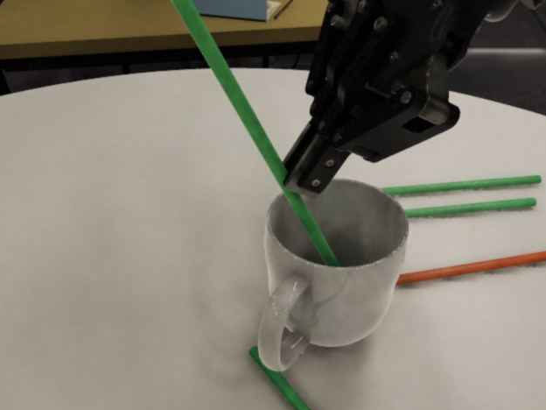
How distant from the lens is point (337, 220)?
0.398 metres

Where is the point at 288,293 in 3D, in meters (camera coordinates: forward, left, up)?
(0.308, -0.009, -0.051)

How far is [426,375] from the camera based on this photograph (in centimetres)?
36.5

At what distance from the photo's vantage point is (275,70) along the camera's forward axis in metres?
0.738

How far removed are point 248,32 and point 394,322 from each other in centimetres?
59.7

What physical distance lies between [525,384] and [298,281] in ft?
0.578

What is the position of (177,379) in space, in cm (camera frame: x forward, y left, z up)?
(36.1, 6.6, -12.0)

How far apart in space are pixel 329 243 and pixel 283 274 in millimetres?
91

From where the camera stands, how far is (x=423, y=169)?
0.553 meters

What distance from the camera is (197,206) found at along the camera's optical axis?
1.663 feet

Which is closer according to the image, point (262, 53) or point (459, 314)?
point (459, 314)

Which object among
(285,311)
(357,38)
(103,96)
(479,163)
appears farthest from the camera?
(103,96)

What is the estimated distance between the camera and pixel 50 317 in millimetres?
402

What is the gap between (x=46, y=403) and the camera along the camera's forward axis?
0.346 meters

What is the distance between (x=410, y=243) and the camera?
468mm

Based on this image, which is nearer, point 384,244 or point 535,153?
point 384,244

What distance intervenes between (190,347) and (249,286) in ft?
0.238

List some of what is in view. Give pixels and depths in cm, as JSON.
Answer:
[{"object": "orange straw", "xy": [406, 279], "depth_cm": 42.5}]
